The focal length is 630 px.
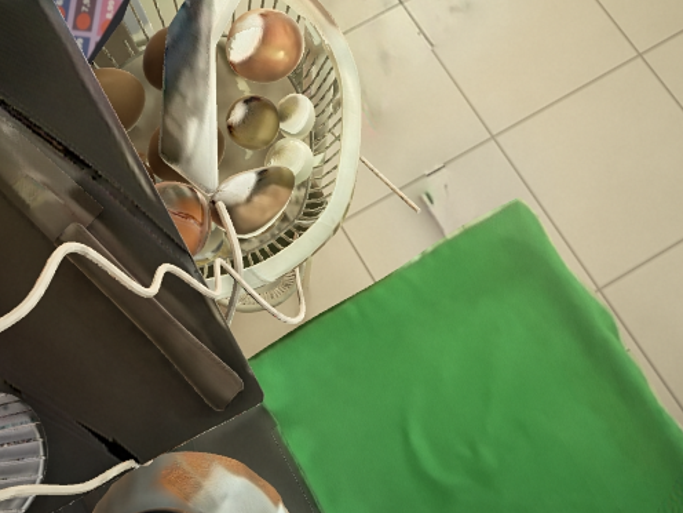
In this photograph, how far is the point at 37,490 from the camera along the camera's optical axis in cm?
30.5

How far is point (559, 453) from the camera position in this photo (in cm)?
64.2

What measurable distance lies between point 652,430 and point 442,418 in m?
0.206

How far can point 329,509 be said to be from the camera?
625mm

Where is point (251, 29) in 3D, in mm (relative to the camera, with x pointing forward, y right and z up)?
(567, -82, 206)

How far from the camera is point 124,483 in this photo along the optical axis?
0.474m

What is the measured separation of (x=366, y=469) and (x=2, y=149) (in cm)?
44.2

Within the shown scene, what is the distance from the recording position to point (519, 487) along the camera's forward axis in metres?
0.634

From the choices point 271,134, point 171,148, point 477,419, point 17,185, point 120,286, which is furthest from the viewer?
point 477,419

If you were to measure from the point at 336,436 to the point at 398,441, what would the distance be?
6.3 centimetres

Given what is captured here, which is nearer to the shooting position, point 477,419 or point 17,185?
point 17,185

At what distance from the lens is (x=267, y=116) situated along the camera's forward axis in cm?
56.7

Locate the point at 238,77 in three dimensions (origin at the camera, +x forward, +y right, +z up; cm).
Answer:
(65.4, -10.8, 18.7)

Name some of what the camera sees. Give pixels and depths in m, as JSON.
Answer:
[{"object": "vegetable", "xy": [244, 193], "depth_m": 0.523}, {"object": "brown onion", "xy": [262, 32], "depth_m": 0.566}, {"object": "green cloth", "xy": [463, 498], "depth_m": 0.630}]

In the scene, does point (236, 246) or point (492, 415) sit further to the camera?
point (492, 415)

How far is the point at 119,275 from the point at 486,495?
46.5 cm

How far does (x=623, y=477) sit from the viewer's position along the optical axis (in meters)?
0.638

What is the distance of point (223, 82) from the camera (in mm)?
652
